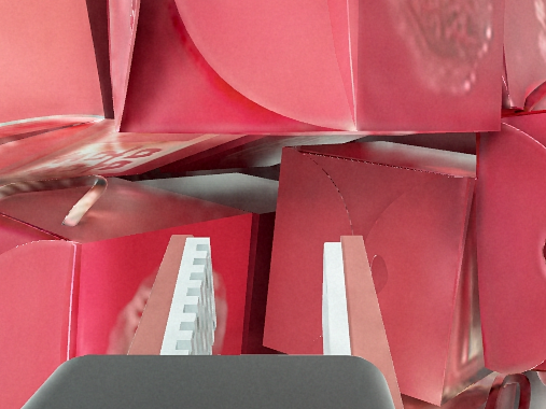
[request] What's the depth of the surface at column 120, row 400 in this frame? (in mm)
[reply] Around 43 mm.
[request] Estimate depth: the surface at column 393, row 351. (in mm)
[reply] Around 270 mm.
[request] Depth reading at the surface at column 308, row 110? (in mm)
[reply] Around 169 mm.
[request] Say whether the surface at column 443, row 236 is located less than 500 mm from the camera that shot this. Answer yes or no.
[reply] Yes.
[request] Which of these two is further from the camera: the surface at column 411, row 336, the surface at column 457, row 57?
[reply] The surface at column 411, row 336.
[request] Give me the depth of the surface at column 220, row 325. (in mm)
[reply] Around 300 mm.
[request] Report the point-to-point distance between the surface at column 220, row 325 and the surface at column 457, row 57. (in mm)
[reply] Around 152 mm.
